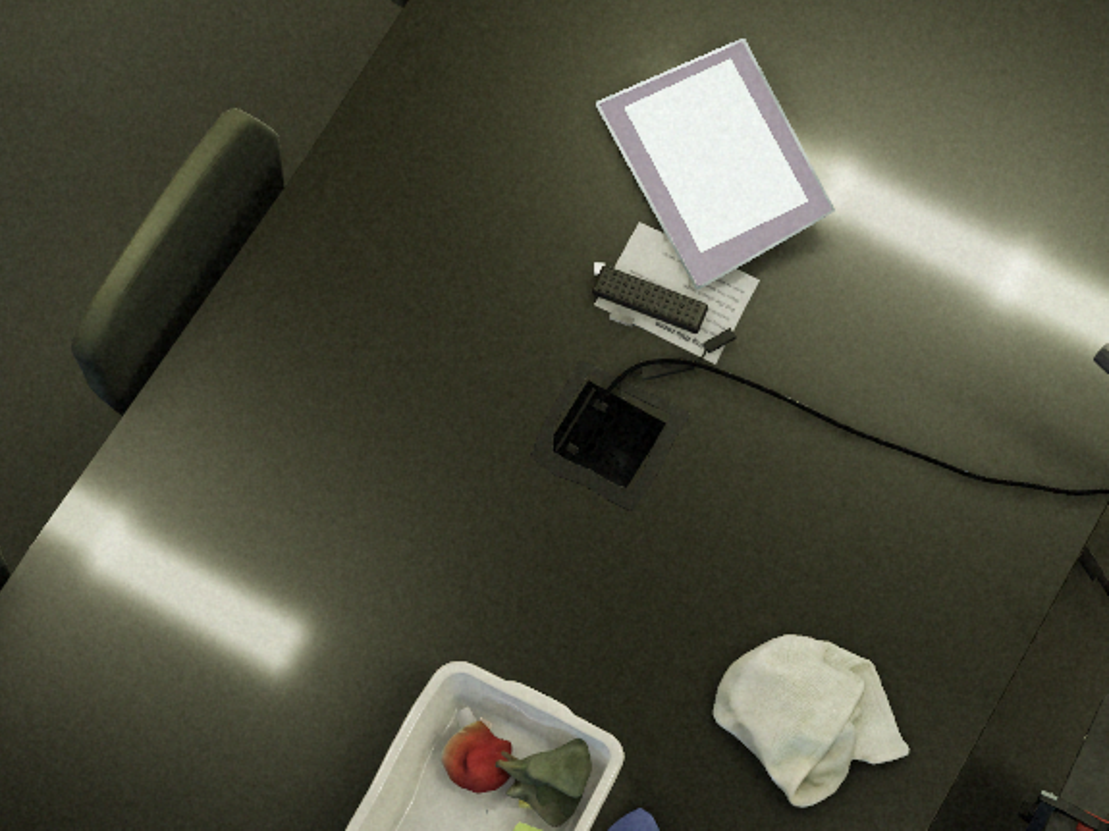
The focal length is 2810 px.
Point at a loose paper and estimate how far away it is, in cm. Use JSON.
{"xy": [658, 261], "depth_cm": 387.7}
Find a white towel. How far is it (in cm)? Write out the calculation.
Position in the image: (820, 695)
Edges: (767, 642), (842, 781)
Apparent span = sqrt((842 - 767)^2 + (781 - 642)^2) = 158 px
Actual span ≈ 20.1 cm
Depth = focal length * actual span / apparent span = 2810 * 20.1 / 158 = 357.5 cm
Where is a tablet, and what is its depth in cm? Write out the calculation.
Position in the image: (683, 137)
Edges: (646, 196), (788, 119)
Apparent span = sqrt((788 - 646)^2 + (196 - 119)^2) = 162 px
Actual span ≈ 22.3 cm
Depth = focal length * actual span / apparent span = 2810 * 22.3 / 162 = 386.8 cm
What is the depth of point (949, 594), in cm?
369.4
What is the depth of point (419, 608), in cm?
373.4
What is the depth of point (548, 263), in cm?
388.9
